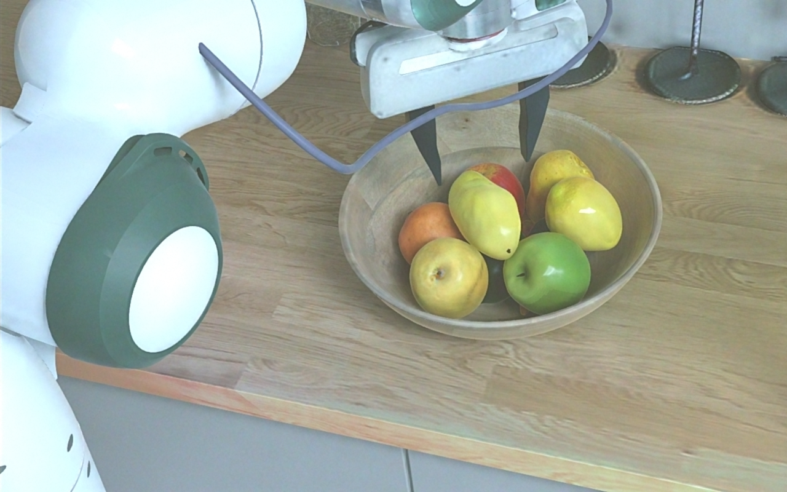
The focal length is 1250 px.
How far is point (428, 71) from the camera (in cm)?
106.6
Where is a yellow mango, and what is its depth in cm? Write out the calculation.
Pixel: (492, 213)
Edges: (468, 241), (502, 188)
Apparent span = √((502 − 468)² + (241 − 188)²) = 63 px
Physical span ≈ 6.2 cm
Distance from the camera = focal length × physical span ÷ apparent span = 1250 × 6.2 ÷ 63 = 123.0 cm
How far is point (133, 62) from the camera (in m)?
0.639
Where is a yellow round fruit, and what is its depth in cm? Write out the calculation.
Pixel: (439, 274)
Edges: (410, 268), (487, 287)
Apparent span = √((487 − 410)² + (287 − 268)²) = 79 px
Physical span ≈ 7.8 cm
Distance from the camera = focal length × physical span ÷ apparent span = 1250 × 7.8 ÷ 79 = 123.4 cm
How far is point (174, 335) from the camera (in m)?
0.635
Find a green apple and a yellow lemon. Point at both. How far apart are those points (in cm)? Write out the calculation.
Green apple: pixel (536, 266), depth ≈ 117.7 cm
Yellow lemon: pixel (592, 202), depth ≈ 120.2 cm
Difference in the image plane ≈ 8.3 cm
Depth difference = 120.2 − 117.7 = 2.5 cm
Distance = √(difference in the image plane² + depth difference²) = √(8.3² + 2.5²) = 8.7 cm
